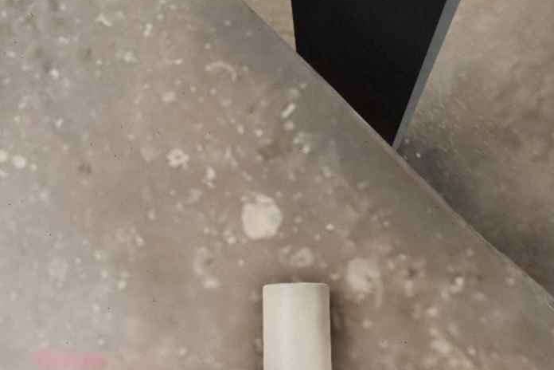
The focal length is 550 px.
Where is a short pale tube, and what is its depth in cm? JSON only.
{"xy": [308, 319], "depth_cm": 17.4}
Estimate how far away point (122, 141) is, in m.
0.211
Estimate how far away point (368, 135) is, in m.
0.208
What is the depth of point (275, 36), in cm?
21.8
